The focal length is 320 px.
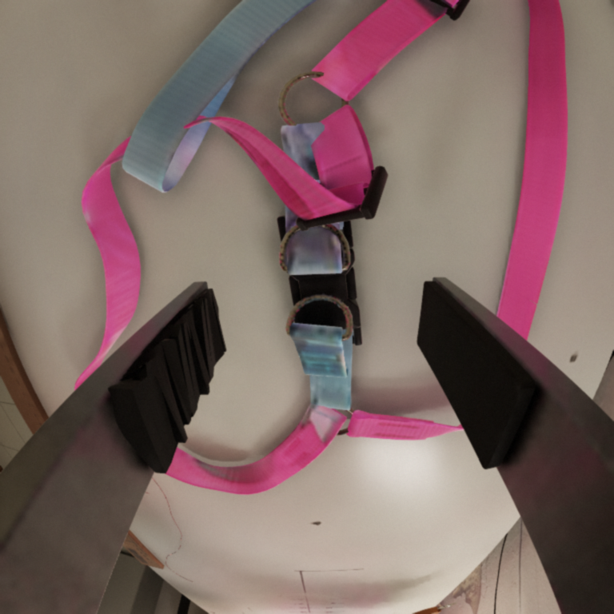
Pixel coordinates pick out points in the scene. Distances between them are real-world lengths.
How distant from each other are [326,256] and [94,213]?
0.311 feet

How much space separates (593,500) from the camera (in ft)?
0.07

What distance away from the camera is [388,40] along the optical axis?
0.265 feet

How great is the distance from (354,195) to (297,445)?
0.13 m

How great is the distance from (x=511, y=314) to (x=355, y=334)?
7.5cm

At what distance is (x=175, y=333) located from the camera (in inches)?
2.20

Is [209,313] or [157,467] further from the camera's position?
[209,313]

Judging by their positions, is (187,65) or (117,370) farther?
(187,65)

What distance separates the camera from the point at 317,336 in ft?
0.37

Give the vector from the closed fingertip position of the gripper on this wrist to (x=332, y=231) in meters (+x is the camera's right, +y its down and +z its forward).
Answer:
(0.005, -0.028, 0.023)

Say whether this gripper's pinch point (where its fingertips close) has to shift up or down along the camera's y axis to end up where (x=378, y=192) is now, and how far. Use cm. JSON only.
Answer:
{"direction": "up", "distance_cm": 3.6}

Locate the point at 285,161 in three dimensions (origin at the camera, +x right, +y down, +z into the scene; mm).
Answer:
(-6, -42, 84)

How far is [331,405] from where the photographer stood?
144 millimetres

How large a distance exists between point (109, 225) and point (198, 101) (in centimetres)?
6.2

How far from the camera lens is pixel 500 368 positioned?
43 mm

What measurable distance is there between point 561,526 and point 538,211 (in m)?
0.12

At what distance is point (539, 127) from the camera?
0.304ft

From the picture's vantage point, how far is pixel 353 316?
127mm

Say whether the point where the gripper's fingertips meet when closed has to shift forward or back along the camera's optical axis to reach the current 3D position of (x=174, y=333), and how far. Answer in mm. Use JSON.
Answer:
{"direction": "back", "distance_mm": 29}

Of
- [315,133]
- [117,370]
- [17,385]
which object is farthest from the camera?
[17,385]

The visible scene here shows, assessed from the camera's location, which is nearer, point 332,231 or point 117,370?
point 117,370

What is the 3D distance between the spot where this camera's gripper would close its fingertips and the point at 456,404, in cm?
4.2

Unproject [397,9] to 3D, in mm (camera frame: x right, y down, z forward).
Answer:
(33, -109, 77)

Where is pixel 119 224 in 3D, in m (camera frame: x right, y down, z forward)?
(-0.079, -0.035, 0.115)

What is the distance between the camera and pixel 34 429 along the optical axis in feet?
0.58

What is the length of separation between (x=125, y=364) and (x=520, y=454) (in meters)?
0.06

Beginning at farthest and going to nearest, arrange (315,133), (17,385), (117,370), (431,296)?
(17,385) → (315,133) → (431,296) → (117,370)
